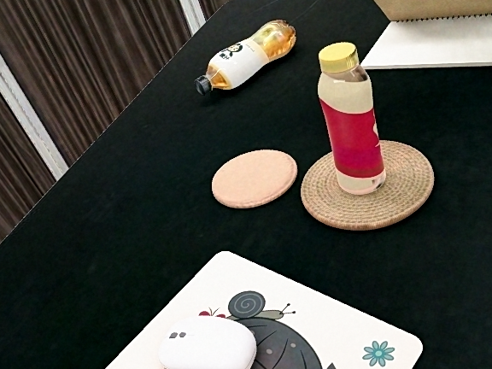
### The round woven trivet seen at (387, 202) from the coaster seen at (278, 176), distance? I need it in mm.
161 millimetres

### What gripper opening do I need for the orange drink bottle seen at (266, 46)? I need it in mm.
58 millimetres

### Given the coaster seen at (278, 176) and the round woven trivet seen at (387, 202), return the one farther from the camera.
The coaster

